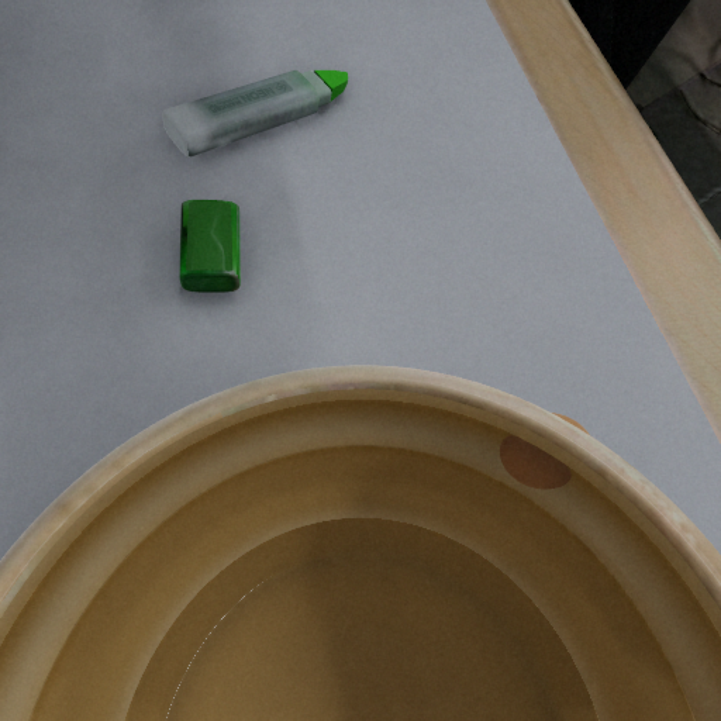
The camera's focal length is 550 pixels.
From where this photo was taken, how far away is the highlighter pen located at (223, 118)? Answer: Approximately 25.6 cm.
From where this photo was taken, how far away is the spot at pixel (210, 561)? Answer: Approximately 11.9 cm.
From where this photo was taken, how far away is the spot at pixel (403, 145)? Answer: Approximately 29.2 cm.
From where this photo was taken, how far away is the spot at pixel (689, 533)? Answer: Approximately 6.2 cm.
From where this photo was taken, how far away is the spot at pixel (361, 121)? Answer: Approximately 29.4 cm.
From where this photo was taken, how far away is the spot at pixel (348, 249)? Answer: Approximately 25.1 cm.
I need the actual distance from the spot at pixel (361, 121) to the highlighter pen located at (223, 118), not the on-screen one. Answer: Approximately 7.7 cm.
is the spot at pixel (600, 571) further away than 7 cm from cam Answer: Yes.
